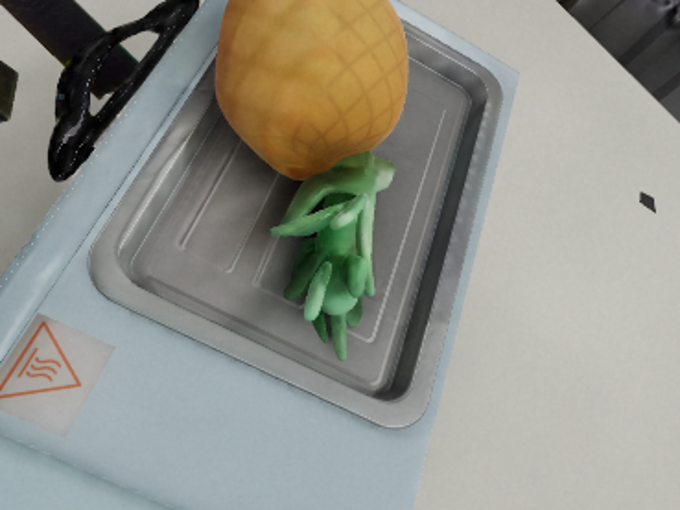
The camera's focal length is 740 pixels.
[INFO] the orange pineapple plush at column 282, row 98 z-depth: 294 mm
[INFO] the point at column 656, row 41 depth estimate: 1919 mm
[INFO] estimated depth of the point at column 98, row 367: 278 mm
